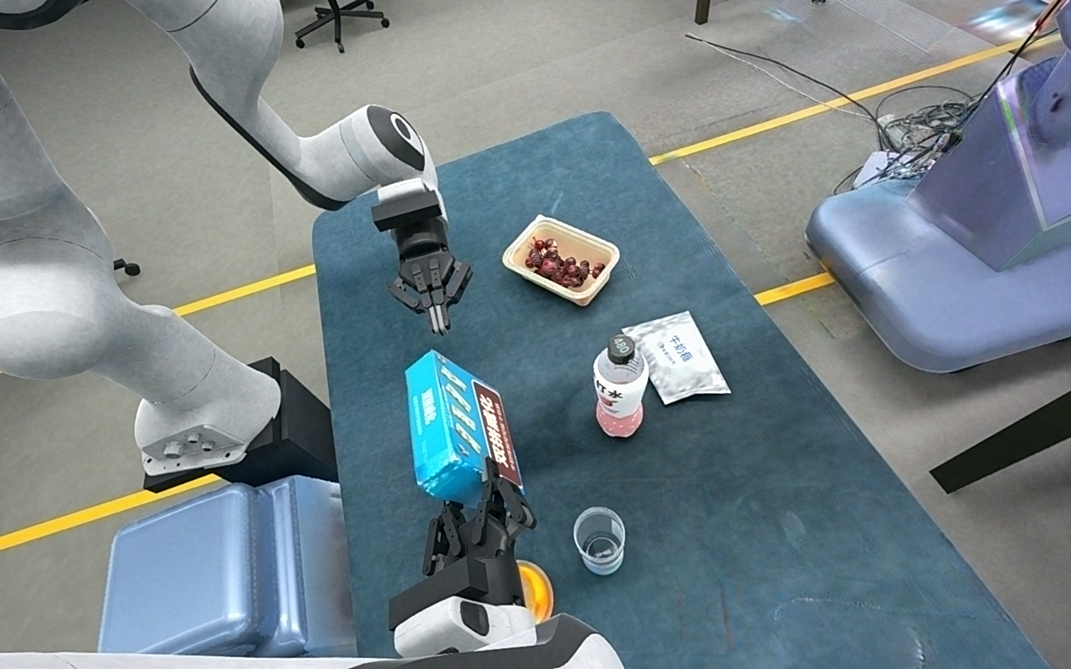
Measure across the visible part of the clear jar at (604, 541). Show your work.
True size: about 5.7 cm
Endpoints: (575, 541), (625, 541)
Size in pixels = 625 - 575 = 50 px
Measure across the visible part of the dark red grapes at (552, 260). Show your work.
True size: about 11.1 cm
Endpoints: (530, 249), (587, 277)
Size in pixels = sqrt((587 - 530)^2 + (277 - 249)^2) = 64 px
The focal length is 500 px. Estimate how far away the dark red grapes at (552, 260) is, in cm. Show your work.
Distance = focal length * true size / size in pixels = 500 * 11.1 / 64 = 86.7 cm
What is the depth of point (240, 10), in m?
0.474
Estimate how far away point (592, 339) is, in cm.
82.6
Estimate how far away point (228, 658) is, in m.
0.181
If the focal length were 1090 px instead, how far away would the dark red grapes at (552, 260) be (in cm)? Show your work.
Distance = focal length * true size / size in pixels = 1090 * 11.1 / 64 = 189.0 cm
